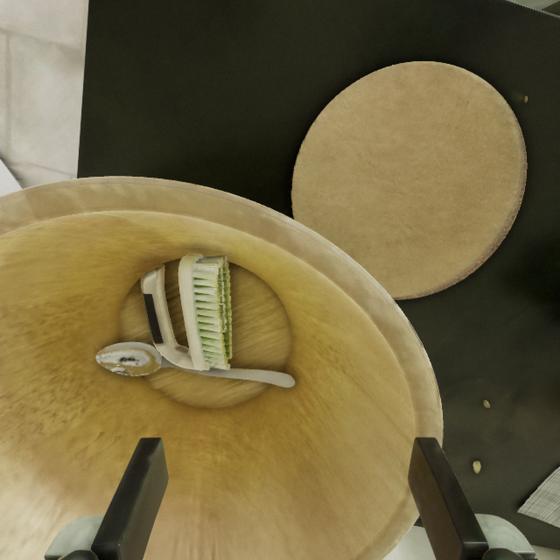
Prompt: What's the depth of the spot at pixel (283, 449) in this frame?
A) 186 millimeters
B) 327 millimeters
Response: B

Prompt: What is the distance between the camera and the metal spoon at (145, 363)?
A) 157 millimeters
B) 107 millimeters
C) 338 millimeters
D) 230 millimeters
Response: C

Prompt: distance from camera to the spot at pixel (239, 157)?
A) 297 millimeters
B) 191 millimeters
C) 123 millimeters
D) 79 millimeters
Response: A

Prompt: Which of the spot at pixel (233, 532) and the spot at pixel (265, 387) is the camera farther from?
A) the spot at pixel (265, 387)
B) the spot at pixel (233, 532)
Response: A

